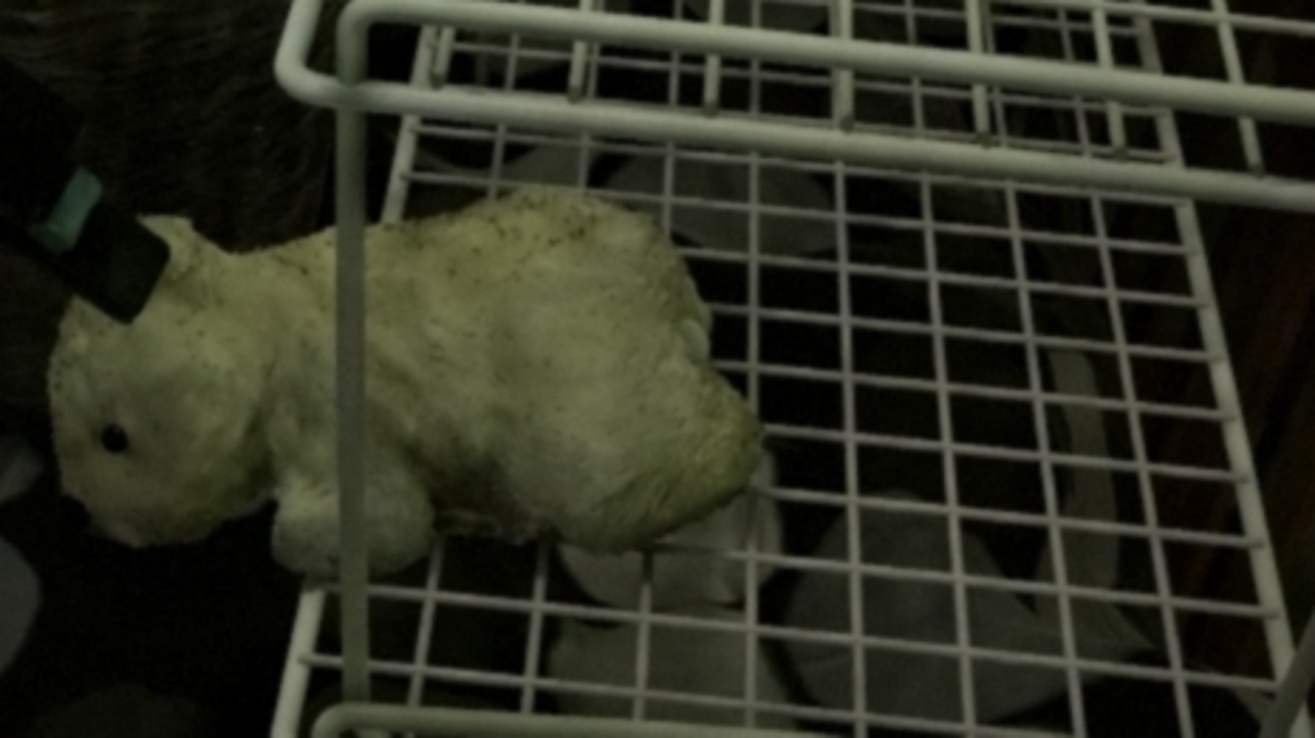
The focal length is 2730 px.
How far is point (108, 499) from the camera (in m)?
0.665
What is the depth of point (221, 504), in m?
0.679
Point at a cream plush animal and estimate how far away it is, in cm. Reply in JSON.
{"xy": [555, 363], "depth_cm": 67.1}
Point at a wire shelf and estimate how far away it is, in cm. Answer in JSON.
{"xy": [352, 247], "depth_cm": 55.3}
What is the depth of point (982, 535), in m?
0.942
